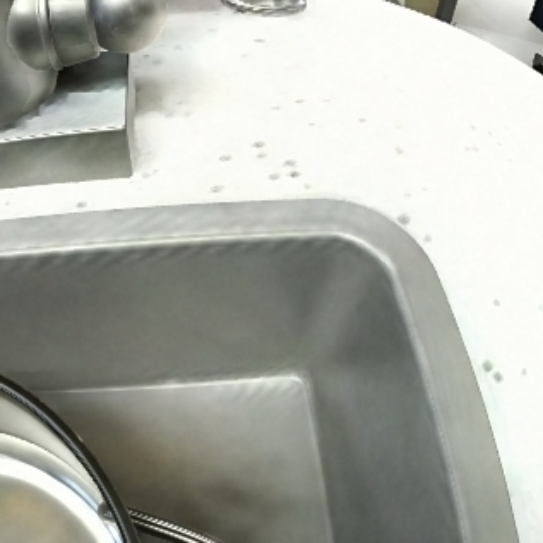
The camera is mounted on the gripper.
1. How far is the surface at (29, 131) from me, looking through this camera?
4.7 inches
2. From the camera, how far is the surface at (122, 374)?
6.3 inches
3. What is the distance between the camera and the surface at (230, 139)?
6.0 inches
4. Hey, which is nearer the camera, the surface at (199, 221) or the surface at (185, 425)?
the surface at (199, 221)
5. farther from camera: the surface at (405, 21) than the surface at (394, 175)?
yes
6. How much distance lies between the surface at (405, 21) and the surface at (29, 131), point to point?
8.3 inches
